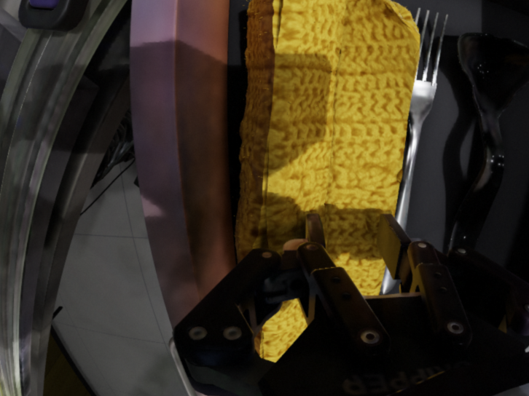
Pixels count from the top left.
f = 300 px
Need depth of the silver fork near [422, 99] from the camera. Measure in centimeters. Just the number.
17.3
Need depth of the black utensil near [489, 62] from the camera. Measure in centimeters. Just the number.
16.0
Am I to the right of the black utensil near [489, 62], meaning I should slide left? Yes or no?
No.
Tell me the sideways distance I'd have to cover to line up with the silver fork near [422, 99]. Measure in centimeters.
right: 5.1
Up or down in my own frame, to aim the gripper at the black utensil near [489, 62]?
up
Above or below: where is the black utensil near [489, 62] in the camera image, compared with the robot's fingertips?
Above.
